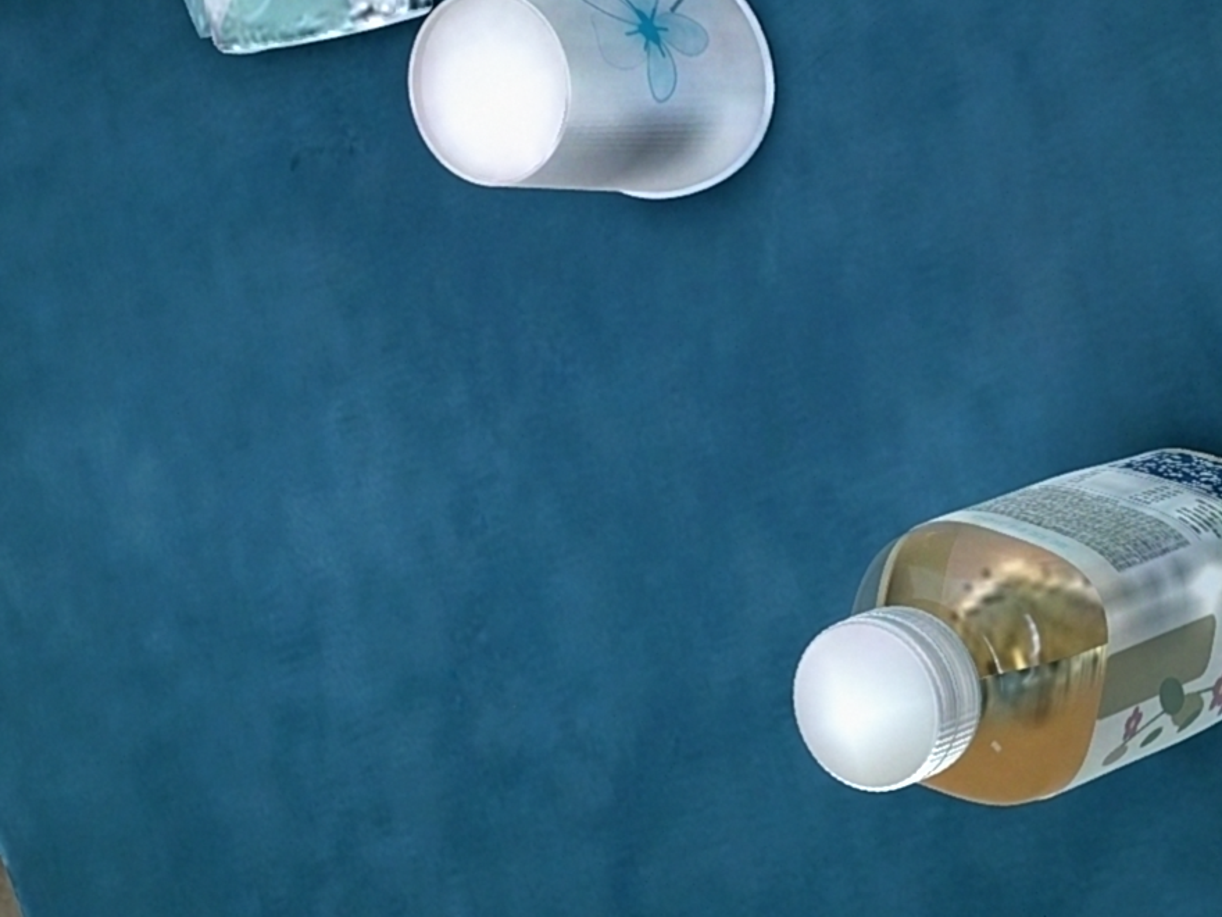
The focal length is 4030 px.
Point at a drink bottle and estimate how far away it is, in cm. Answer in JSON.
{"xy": [1093, 642], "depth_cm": 92.6}
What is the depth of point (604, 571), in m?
1.160
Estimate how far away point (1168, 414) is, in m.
1.054
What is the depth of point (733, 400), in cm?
112.8
